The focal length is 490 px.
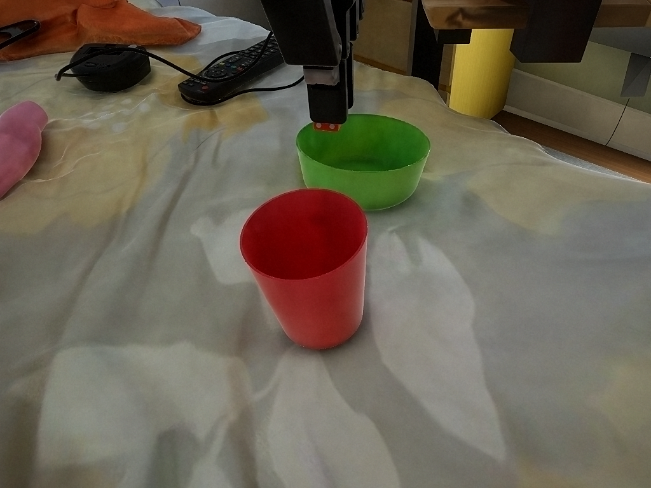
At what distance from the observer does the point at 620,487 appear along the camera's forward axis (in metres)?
0.253

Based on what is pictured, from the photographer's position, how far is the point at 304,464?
26.3cm

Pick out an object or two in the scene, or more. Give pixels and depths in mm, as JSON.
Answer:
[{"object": "black cable", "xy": [61, 74], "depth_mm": 478}, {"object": "red cup", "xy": [308, 230], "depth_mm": 331}]

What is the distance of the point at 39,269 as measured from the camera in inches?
16.41

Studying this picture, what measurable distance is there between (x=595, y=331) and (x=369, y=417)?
0.160 m

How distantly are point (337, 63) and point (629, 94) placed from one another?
171.5 cm

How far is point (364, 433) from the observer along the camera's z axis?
287 millimetres

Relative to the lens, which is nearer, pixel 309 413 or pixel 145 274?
pixel 309 413

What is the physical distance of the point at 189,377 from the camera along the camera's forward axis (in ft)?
1.048

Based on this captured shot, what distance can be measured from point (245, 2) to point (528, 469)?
2024 millimetres

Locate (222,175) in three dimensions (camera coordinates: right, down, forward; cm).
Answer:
(-9.9, -6.6, 47.2)

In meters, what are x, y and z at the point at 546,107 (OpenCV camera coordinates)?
(0.822, -0.508, 1.824)

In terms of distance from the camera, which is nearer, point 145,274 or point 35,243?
point 145,274

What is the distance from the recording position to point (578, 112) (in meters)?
1.746

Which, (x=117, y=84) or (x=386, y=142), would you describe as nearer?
(x=386, y=142)

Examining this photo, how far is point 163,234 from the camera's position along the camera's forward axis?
1.400 ft

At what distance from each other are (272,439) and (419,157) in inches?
11.34

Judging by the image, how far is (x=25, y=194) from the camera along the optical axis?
0.490m
